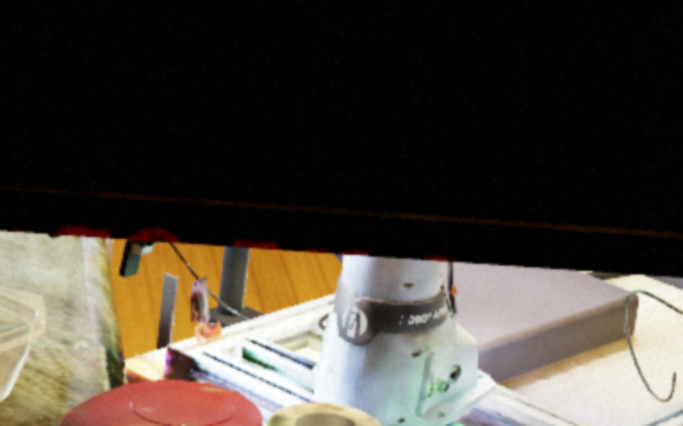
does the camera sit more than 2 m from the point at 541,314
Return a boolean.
True
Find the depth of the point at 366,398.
2.66 m
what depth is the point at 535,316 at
2.97 m
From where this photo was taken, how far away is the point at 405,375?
2.65 m
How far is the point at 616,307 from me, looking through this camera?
3.05 m
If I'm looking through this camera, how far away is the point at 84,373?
2.51 m
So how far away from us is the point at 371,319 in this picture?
2.64 m
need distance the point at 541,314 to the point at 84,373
0.69 m
